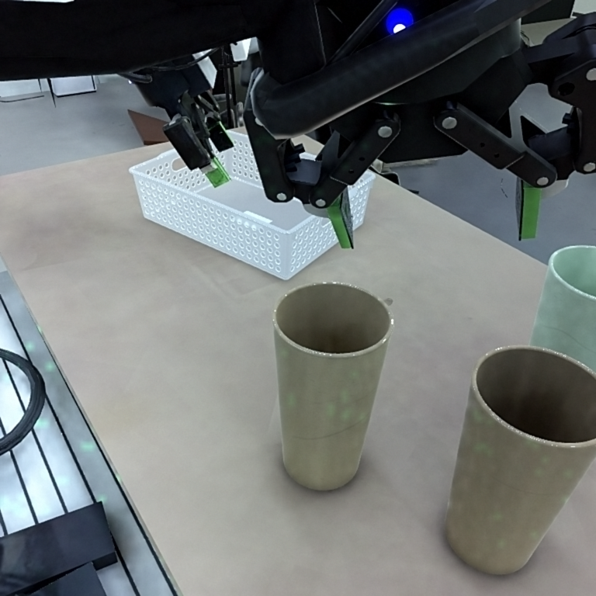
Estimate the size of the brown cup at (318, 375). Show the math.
True size ≈ 17.0 cm
Edges: (292, 478), (342, 282)
Apparent size = √((342 - 292)² + (478 - 282)²) = 202 px
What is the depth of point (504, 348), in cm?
39.3
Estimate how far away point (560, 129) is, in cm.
25.1
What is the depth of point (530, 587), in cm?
42.3
